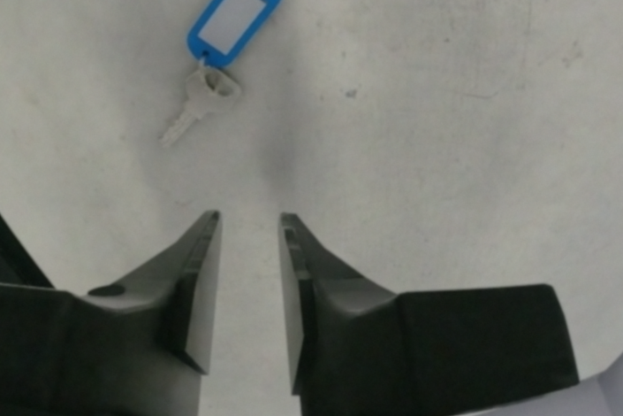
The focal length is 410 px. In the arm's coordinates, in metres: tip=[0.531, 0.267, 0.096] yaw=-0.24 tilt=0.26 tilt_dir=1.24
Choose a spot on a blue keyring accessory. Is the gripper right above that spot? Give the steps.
Blue keyring accessory: at (245, 19)
Spot straight below the gripper: (250, 120)
Gap right in the image ≈ -0.002 m
Gap up in the image ≈ 0.051 m
Image right, in the arm's axes = (cos(yaw), sin(yaw)) = (cos(-0.24), sin(-0.24)) = (0.971, -0.238)
Image up, in the arm's axes = (-sin(yaw), cos(yaw)) = (0.238, 0.971)
Move = gap right * image right + gap up * image up = -0.002 * (0.971, -0.238) + 0.051 * (0.238, 0.971) = (0.010, 0.050) m
Goal = tip + move = (0.531, 0.267) + (0.010, 0.050) = (0.541, 0.317) m
Length of the move = sqrt(0.010^2 + 0.050^2) = 0.051 m
Lined up (within 0.02 m)? 0.051 >= 0.02, so no
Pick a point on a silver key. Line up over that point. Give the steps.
Silver key: at (194, 104)
Spot straight below the gripper: (250, 120)
Gap right in the image ≈ -0.025 m
Gap up in the image ≈ 0.010 m
Image right, in the arm's axes = (cos(yaw), sin(yaw)) = (cos(-0.24), sin(-0.24)) = (0.971, -0.238)
Image up, in the arm's axes = (-sin(yaw), cos(yaw)) = (0.238, 0.971)
Move = gap right * image right + gap up * image up = -0.025 * (0.971, -0.238) + 0.010 * (0.238, 0.971) = (-0.022, 0.016) m
Goal = tip + move = (0.531, 0.267) + (-0.022, 0.016) = (0.509, 0.283) m
Length of the move = sqrt((-0.022)^2 + 0.016^2) = 0.027 m
Lined up before the move (within 0.02 m)? 0.027 >= 0.02, so no
